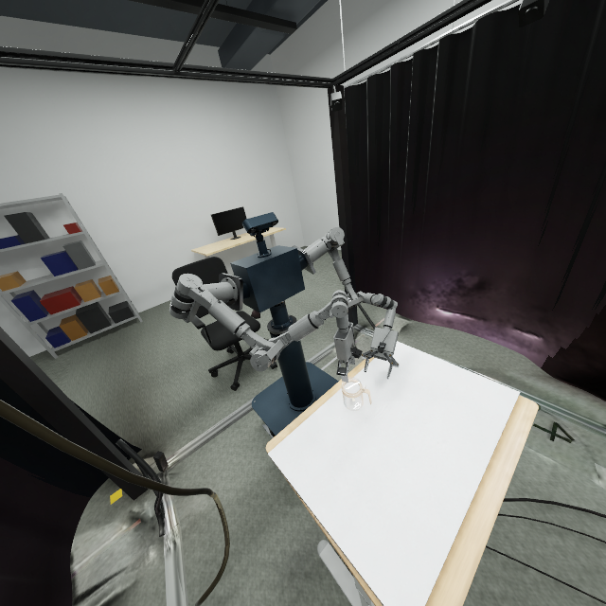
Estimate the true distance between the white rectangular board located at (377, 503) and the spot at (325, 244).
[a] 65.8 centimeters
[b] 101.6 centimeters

b

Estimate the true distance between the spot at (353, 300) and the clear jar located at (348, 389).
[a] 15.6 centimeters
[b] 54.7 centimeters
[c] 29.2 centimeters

b

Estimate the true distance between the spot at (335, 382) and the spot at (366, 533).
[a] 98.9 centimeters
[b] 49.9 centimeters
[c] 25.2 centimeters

a

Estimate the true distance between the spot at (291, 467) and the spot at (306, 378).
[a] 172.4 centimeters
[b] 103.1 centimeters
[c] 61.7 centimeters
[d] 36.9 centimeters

c

